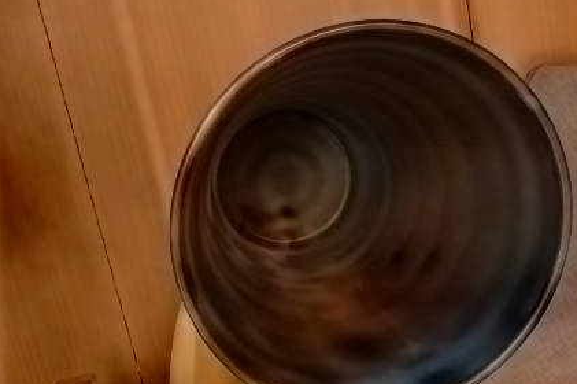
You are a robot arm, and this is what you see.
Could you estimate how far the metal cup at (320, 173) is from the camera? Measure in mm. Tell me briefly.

That's 195 mm.

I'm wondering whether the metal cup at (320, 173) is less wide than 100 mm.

Yes.

